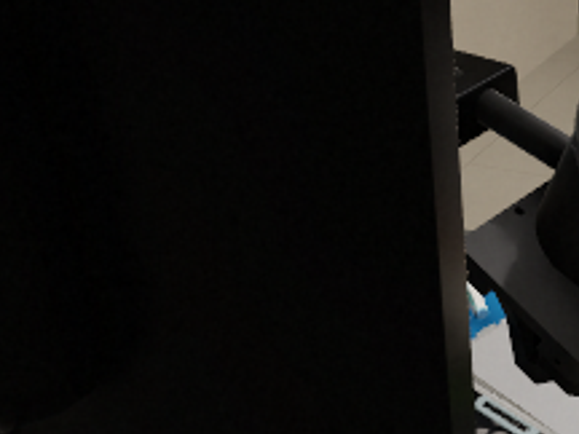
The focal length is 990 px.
Q1. Please report the distance between the lens and point <470, 223>.
A1. 87.7 in or so.

Q2. Of point <226, 250> and point <553, 162>, which has the smaller depth?
A2. That would be point <226, 250>.

Q3. Tell me how far into the scene point <20, 12> sits, measured from the camera.
A3. About 8.9 in.

Q4. is point <135, 357> more distant from the lens than point <28, 17>
A4. yes

Q5. Give the depth of point <218, 387> relative to the camera.
A5. About 9.5 in.

Q6. Next, the distance between point <20, 12> and point <218, 387>.
A6. They're about 3.9 in apart.

